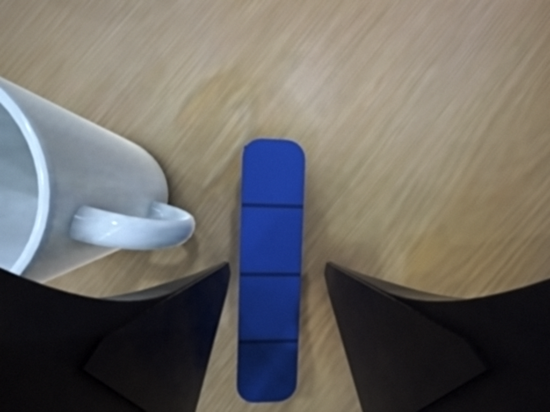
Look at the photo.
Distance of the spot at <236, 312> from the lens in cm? 16
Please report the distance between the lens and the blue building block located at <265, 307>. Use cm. 10
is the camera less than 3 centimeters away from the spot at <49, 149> No.
